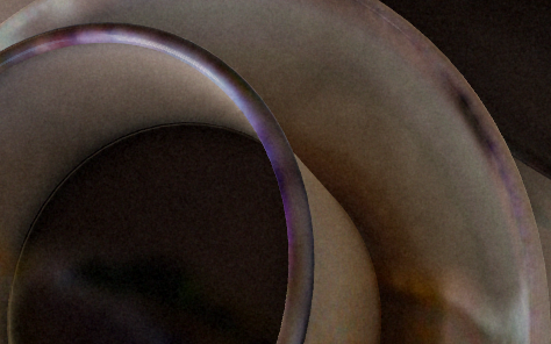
What's the z-distance of the surface at (436, 91) from the camera? Roughly 173 mm from the viewpoint.
What is the Euclidean distance between the surface at (333, 135) and the surface at (216, 141)? Roughly 37 mm.
Let me know the depth of the surface at (537, 124). Around 238 mm.
